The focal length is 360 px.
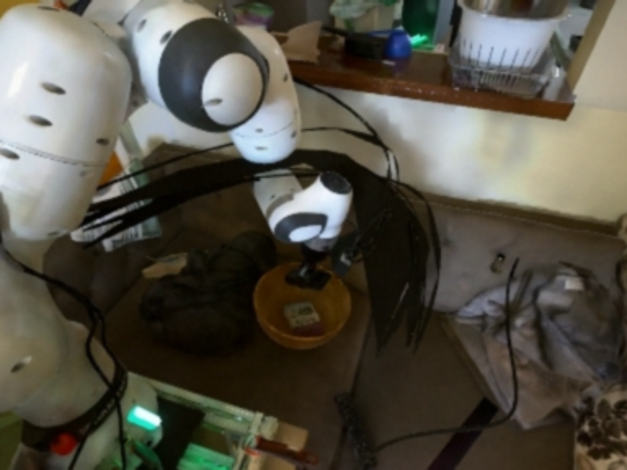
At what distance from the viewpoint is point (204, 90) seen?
13.03 inches

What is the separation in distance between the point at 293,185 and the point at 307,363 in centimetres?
55.8

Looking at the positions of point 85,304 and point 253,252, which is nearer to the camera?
point 85,304

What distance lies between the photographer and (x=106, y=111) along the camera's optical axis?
1.102 ft

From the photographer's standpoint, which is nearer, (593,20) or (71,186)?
(71,186)

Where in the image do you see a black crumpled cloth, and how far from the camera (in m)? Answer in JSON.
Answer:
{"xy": [191, 307], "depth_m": 1.013}

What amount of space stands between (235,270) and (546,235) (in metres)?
0.896

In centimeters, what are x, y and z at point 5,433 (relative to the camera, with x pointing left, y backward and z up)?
(52.1, -67.0, -33.9)

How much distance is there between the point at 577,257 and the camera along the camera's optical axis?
0.943 m

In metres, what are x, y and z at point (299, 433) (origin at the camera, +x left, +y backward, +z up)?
(0.021, -0.635, -0.347)

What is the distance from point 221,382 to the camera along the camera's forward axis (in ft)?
3.291

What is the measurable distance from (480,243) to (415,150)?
0.347 m

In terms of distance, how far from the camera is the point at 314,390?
98.2 centimetres

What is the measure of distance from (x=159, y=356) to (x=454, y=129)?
3.495 feet

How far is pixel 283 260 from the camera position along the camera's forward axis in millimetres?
1344

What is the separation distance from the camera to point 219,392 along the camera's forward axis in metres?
0.984

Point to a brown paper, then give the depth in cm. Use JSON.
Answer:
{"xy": [307, 43], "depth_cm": 105.2}

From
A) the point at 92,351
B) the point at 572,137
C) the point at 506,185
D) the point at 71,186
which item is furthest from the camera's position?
the point at 506,185

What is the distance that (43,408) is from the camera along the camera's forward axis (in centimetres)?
46.3
